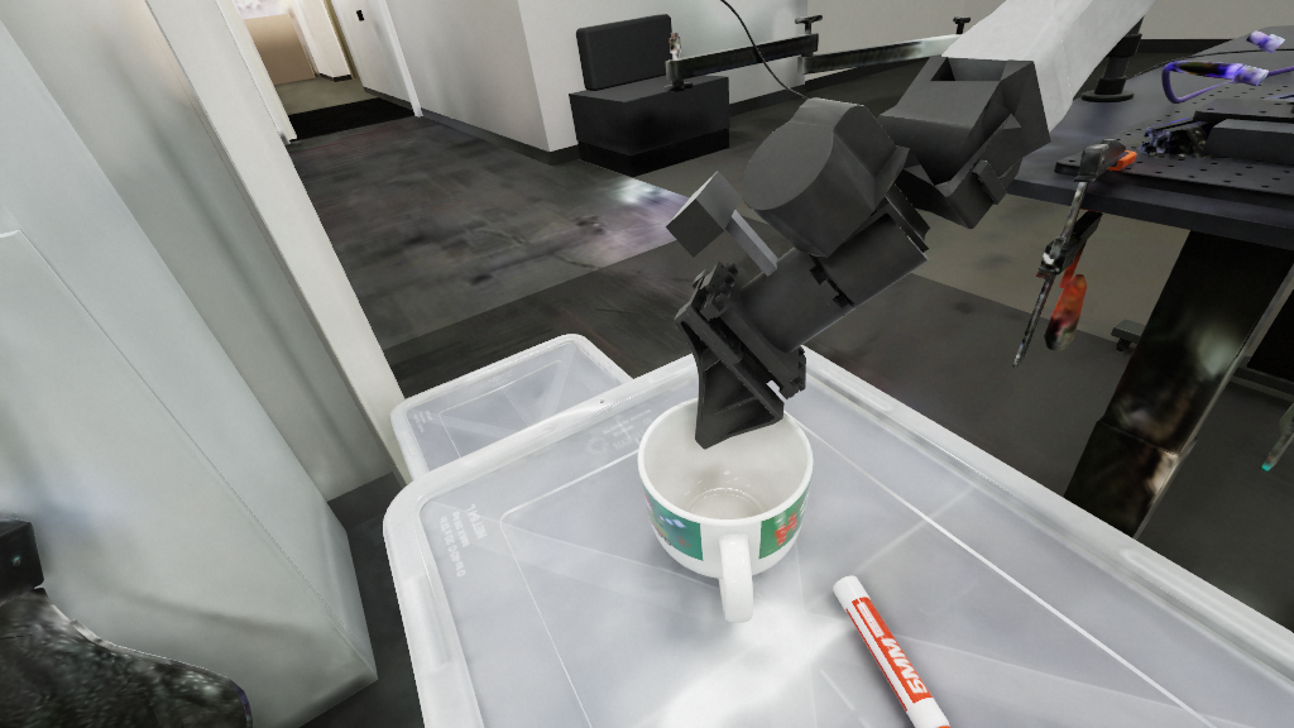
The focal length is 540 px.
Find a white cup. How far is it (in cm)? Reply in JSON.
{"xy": [746, 493], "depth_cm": 44.3}
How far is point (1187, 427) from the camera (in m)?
0.607
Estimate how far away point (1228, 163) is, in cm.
52.7
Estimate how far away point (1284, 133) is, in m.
0.499
